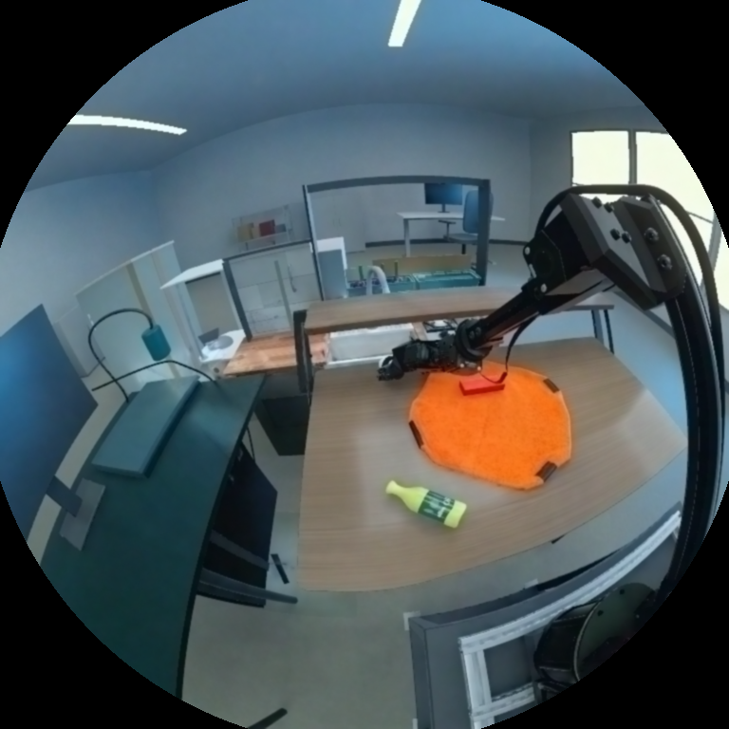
<question>Where along the depth axis is the laptop @ (129,439), counting from the camera, in centimeters?</question>
<answer>49.5 centimetres.</answer>
<question>Depth reading at the orange cloth @ (525,425), in centimeters?</question>
<answer>Somewhere near 38.2 centimetres.</answer>
<question>Could you tell me how far apart the spot at pixel (416,474) and the orange cloth @ (525,425) really are, in centimeters?</question>
<answer>About 20.9 centimetres.</answer>
<question>Range to the spot at pixel (451,449), in centimeters?</question>
<answer>Maybe 37.1 centimetres.</answer>
<question>Is the spot at pixel (304,501) in excess of 17 centimetres from the lens? Reply YES or NO.</question>
<answer>YES</answer>
<question>How much farther into the scene does the spot at pixel (339,397) lie than the spot at pixel (416,474), in centimeters?</question>
<answer>14.5 centimetres.</answer>
